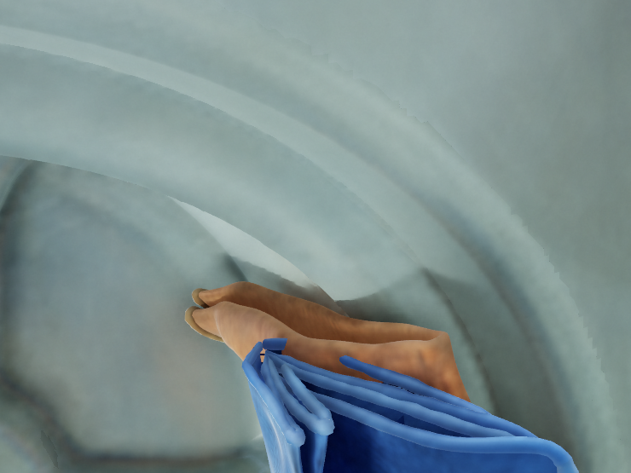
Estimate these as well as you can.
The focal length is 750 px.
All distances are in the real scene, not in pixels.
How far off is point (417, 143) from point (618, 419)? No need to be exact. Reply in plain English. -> About 8 centimetres.
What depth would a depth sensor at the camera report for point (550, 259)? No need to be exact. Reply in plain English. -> I'd estimate 13 centimetres.
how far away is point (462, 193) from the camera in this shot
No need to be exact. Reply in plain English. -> I'd estimate 12 centimetres.
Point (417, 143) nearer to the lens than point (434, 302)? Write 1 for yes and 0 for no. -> 1
